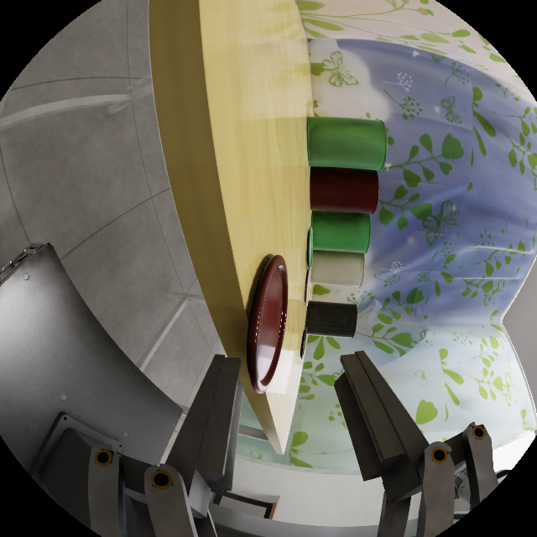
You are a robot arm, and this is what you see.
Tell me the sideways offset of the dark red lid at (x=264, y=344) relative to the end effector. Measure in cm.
left: 1.3 centimetres
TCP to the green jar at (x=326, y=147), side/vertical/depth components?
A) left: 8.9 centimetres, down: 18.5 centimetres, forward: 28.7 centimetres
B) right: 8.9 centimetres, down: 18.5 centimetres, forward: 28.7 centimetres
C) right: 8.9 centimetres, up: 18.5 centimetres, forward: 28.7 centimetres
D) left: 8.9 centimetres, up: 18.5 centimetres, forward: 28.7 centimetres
C
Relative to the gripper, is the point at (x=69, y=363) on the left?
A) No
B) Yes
B
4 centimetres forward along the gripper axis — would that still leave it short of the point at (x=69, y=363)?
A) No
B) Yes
B
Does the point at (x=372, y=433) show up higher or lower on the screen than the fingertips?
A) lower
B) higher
A
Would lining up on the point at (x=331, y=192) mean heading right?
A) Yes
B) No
A
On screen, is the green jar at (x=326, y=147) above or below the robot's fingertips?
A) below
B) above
B
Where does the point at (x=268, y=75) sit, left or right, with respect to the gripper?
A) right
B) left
B
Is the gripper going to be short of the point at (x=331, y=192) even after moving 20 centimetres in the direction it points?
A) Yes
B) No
A
